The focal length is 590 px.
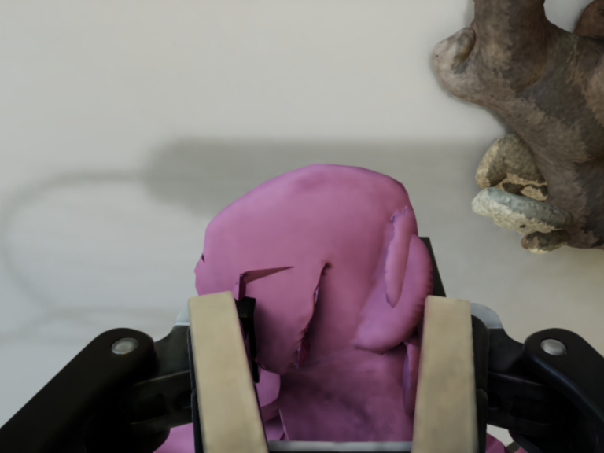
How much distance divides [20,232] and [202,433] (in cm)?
34.8

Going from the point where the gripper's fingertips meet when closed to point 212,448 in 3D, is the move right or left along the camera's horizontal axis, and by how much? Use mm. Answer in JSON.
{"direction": "left", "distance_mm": 24}

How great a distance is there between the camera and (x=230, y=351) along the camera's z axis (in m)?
0.11

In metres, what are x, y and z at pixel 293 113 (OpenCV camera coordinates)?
(-0.005, -0.066, 0.349)

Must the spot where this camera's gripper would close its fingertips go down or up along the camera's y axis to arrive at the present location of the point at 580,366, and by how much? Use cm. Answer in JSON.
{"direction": "down", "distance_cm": 1.7}

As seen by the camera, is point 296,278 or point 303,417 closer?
point 296,278

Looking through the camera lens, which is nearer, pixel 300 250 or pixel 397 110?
pixel 300 250

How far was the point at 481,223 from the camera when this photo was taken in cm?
37.9

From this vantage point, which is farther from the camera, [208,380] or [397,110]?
[397,110]

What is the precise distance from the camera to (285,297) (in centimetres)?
14.2

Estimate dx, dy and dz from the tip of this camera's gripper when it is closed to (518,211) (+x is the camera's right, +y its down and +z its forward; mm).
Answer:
(103, -18, 129)

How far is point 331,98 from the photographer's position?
343mm

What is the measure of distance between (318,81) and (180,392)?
24.0 cm

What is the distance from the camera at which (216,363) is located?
10.9cm

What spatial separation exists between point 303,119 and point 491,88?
111 millimetres

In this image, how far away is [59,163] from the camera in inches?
14.67

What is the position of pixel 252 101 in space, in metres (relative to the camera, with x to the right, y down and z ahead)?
(-0.029, -0.072, 0.346)

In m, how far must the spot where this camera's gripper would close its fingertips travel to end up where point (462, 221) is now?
0.22

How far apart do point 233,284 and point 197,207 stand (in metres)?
0.25

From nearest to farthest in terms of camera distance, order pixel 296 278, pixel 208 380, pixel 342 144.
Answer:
pixel 208 380, pixel 296 278, pixel 342 144

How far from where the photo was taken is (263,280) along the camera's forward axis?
0.14 m

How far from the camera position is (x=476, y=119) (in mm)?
345

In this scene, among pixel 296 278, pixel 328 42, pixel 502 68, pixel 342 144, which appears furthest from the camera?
pixel 342 144

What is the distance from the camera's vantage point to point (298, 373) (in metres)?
0.16

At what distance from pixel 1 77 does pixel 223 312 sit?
0.29m

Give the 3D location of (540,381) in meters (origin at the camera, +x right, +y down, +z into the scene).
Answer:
(0.050, 0.032, 0.121)

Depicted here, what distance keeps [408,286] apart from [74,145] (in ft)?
0.95
